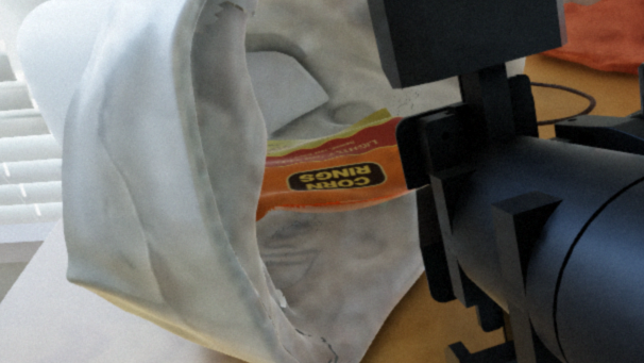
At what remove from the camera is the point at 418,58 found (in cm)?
13.7

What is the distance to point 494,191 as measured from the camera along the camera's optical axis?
4.88 inches

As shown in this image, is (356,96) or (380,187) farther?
(356,96)

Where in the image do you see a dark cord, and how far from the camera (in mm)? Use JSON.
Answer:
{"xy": [582, 94], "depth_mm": 378}

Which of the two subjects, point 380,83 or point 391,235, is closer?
point 391,235

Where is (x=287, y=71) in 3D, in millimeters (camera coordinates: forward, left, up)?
(379, 31, 97)

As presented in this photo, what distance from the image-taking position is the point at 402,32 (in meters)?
0.137

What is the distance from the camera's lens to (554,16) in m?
0.136

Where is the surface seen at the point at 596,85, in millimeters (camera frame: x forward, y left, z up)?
(435, -282, 98)

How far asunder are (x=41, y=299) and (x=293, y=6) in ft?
0.952

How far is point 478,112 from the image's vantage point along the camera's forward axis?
15.0 cm

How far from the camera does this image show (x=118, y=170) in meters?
0.152

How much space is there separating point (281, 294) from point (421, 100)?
0.703ft

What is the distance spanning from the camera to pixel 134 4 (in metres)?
0.133

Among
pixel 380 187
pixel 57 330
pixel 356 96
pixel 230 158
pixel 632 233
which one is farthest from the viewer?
pixel 356 96

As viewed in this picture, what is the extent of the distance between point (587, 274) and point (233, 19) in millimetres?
116

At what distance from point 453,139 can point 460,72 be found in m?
0.027

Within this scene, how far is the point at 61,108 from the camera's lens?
9.43 inches
